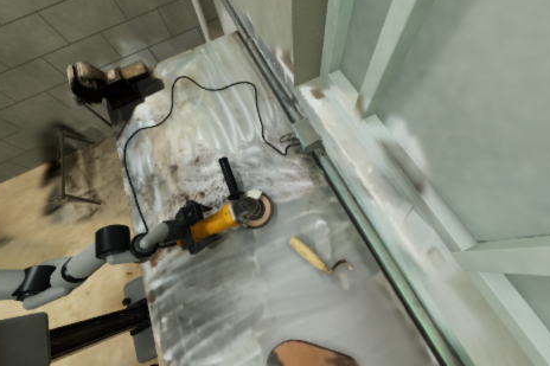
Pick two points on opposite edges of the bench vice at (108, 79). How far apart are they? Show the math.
Actual span: about 13.7 cm
Edge pixels: (97, 92), (120, 67)
Span in pixels = sqrt((120 - 97)^2 + (92 - 67)^2) = 34 px
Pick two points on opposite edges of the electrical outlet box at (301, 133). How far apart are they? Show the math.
Actual span: about 10.9 cm
Edge pixels: (295, 122), (312, 151)
Span in pixels = sqrt((312 - 295)^2 + (151 - 122)^2) = 34 px
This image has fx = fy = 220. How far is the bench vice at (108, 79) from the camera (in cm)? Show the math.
Distance = focal length * actual span / span in pixels = 220 * 13.7 / 34 = 88.6 cm
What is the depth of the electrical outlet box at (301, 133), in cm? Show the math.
Distance = focal length * actual span / span in pixels = 220 * 10.9 / 34 = 70.5 cm
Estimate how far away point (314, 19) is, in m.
0.553
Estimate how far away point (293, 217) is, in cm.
71.0
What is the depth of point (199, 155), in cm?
83.4
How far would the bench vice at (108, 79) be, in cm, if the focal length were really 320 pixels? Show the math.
Distance = focal length * actual span / span in pixels = 320 * 13.7 / 34 = 128.9 cm
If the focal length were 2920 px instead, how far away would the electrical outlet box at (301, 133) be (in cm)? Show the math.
Distance = focal length * actual span / span in pixels = 2920 * 10.9 / 34 = 936.1 cm
